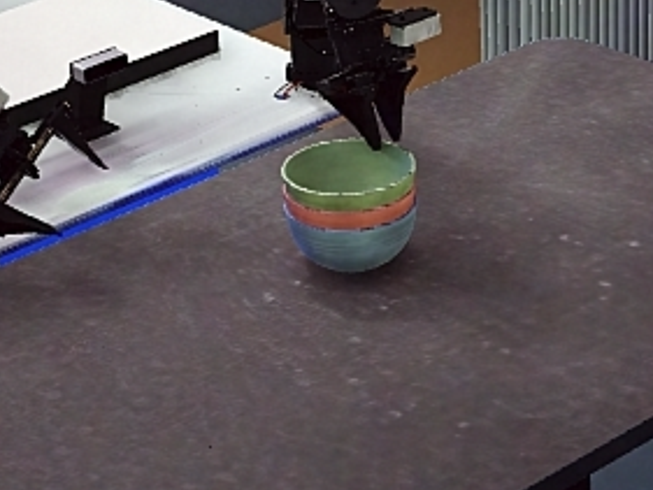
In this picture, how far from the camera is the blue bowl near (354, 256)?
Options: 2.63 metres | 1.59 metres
2.63 metres
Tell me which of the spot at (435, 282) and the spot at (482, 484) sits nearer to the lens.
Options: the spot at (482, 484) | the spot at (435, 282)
the spot at (482, 484)
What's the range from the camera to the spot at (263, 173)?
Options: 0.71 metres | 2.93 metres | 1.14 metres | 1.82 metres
2.93 metres
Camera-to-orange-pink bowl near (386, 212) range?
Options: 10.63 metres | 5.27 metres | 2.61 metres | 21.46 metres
2.61 metres
